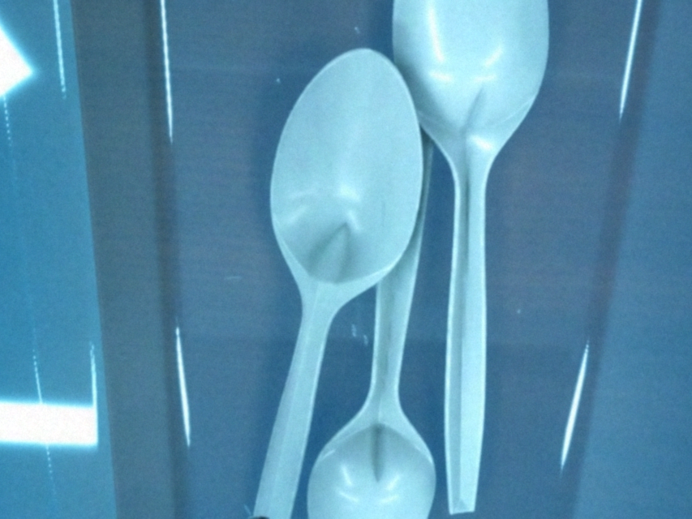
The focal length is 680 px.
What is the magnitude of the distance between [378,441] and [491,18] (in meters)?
0.11

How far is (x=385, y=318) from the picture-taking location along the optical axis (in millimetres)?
181

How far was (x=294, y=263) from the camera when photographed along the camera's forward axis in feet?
0.57

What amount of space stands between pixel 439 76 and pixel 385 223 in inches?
1.50

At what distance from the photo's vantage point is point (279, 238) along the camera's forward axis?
0.17m

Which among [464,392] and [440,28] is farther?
[464,392]

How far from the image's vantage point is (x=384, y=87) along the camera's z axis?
150 mm

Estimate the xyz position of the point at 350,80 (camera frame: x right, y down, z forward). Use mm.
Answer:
(1, -40, 153)

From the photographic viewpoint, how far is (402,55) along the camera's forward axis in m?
0.15

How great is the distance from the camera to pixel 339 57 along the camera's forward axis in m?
0.15

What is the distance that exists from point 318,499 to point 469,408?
5.0 cm

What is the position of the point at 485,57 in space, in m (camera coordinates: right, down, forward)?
(0.030, -0.044, 0.147)

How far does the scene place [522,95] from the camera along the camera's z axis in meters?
0.16

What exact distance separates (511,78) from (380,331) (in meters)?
0.07

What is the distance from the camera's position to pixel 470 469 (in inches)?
7.71

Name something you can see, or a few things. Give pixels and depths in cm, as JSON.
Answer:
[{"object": "white spoon", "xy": [496, 43], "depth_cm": 14.7}]

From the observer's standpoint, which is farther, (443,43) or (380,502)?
(380,502)
